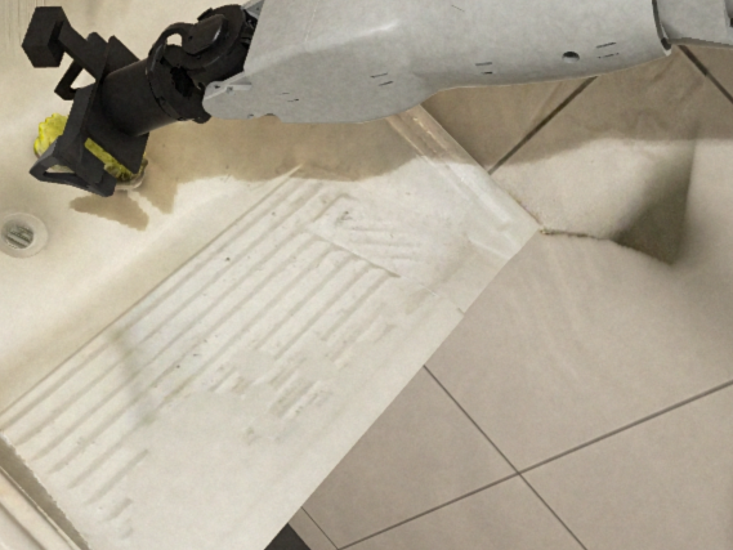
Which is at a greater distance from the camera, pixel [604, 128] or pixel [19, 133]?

pixel [19, 133]

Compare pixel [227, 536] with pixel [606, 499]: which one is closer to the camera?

pixel [227, 536]

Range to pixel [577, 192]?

0.911 meters

